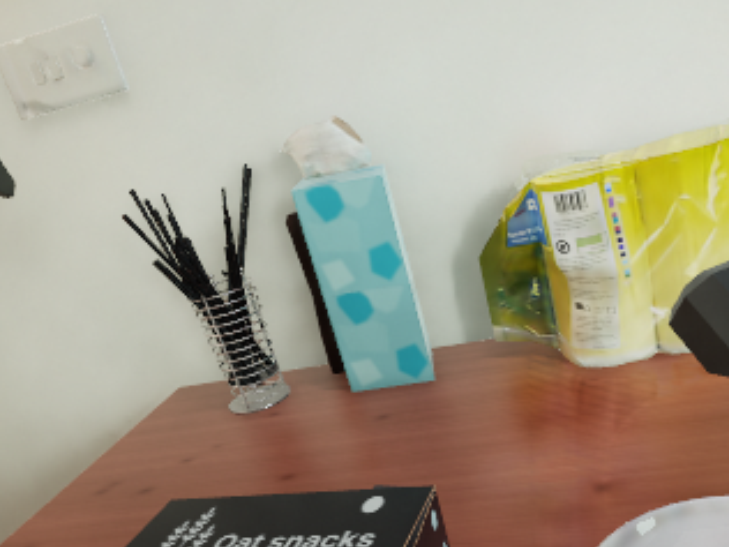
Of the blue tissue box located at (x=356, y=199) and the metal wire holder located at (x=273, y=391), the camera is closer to the blue tissue box.
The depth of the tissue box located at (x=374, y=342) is 93.6 cm.
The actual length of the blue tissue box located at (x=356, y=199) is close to 19.8 cm.
